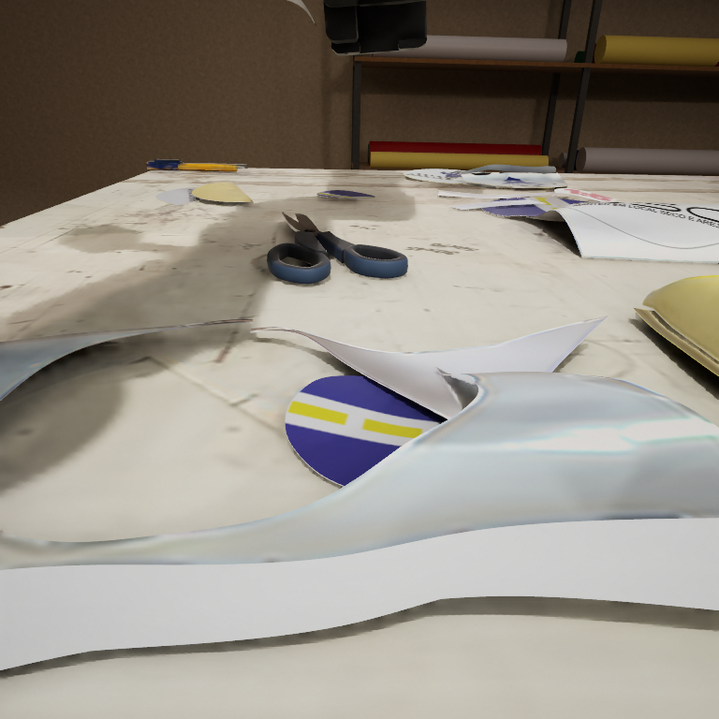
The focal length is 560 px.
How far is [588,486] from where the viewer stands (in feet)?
0.275

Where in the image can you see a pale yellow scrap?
(227, 191)

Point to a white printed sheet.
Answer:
(700, 236)

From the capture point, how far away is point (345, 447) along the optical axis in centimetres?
13.1

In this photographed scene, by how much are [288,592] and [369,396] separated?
0.082m

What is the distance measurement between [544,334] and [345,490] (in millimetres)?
116

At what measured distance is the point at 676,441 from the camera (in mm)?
93

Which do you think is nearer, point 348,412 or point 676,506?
point 676,506

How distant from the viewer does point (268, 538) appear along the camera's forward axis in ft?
0.260

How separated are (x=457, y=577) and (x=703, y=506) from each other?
1.46 inches

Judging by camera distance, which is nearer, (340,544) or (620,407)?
(340,544)

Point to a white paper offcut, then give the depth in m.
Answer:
(516, 490), 0.083 m

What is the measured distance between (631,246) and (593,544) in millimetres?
287

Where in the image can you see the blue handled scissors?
[312,242]

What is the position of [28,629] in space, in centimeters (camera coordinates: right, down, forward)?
(-4.4, 3.6, 7.4)

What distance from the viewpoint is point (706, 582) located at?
7.6 centimetres

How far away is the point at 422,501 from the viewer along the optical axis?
0.083m

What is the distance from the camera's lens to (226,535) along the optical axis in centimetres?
8.0

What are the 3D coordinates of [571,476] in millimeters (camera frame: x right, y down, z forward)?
(33, 18, 86)

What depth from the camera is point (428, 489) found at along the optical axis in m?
0.085

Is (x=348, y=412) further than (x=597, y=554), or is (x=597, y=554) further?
(x=348, y=412)
